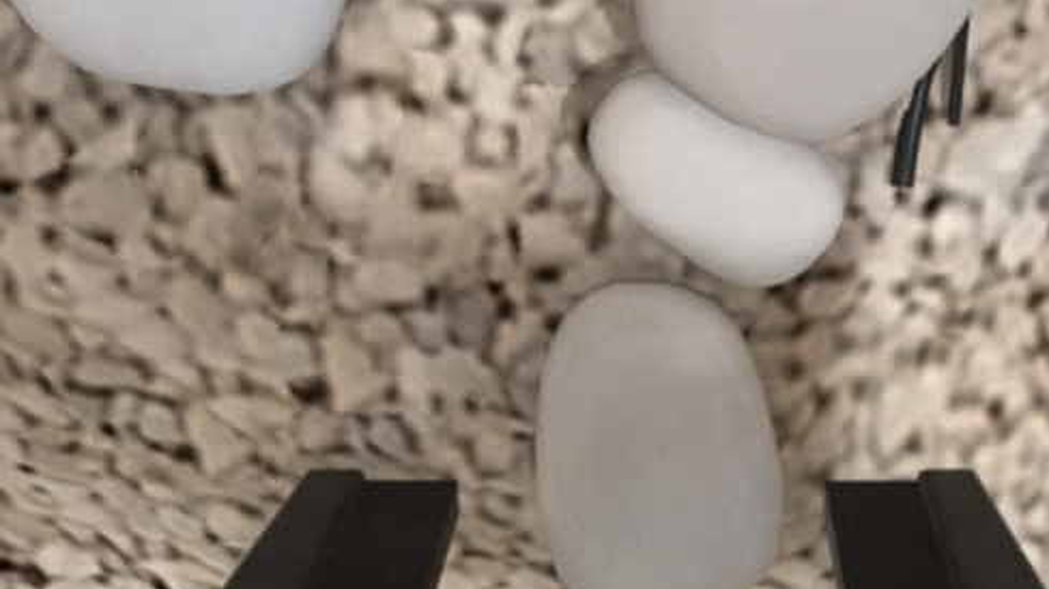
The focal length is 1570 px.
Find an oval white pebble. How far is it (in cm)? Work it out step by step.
Location: (680, 400)
Edges: (535, 454), (777, 454)
Apparent span = 777 − 535 = 242 px
Physical span ≈ 2.1 cm
Distance = focal length × physical span / apparent span = 1570 × 2.1 / 242 = 13.6 cm
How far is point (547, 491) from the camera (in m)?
0.135
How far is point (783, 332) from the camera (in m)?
0.143
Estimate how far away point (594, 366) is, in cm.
12.9
